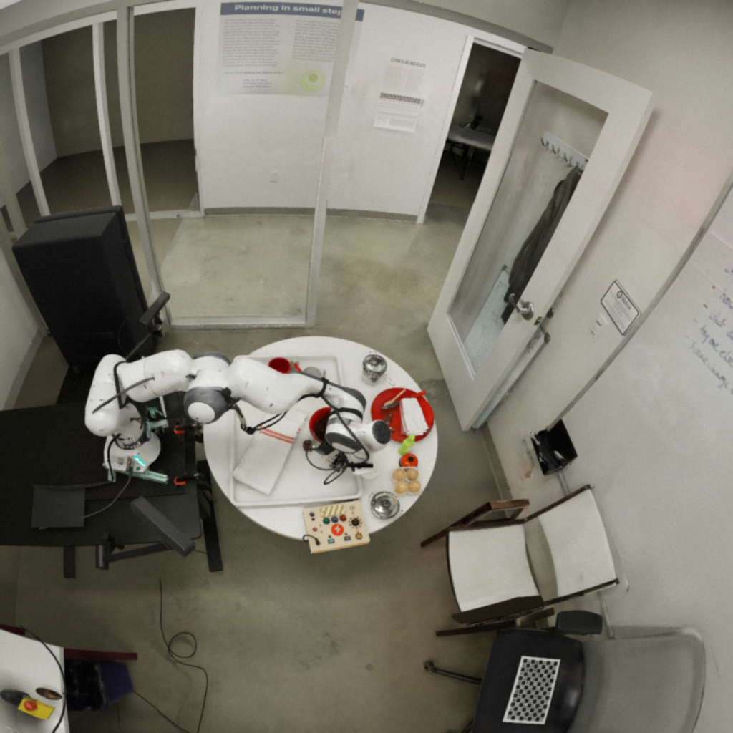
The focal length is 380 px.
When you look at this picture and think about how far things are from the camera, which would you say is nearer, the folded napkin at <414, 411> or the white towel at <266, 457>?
The white towel
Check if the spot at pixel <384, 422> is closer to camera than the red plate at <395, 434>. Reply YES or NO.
YES
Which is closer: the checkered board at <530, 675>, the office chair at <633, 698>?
The office chair
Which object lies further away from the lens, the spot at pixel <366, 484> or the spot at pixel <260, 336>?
The spot at pixel <260, 336>
